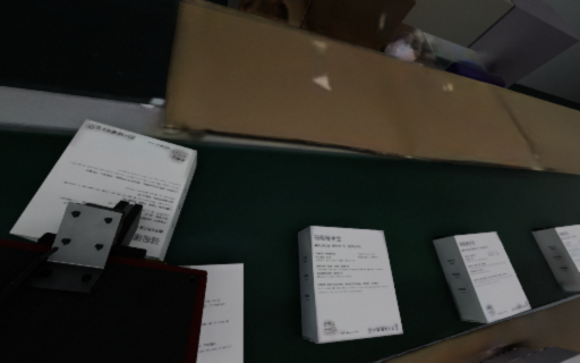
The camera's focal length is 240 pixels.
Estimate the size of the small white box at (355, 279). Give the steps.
True size ≈ 12.7 cm
Endpoints: (300, 286), (391, 275)
Size in pixels = √((391 − 300)² + (286 − 275)²) = 92 px
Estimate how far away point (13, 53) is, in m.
0.309
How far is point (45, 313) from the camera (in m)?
0.113
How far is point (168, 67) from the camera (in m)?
0.386
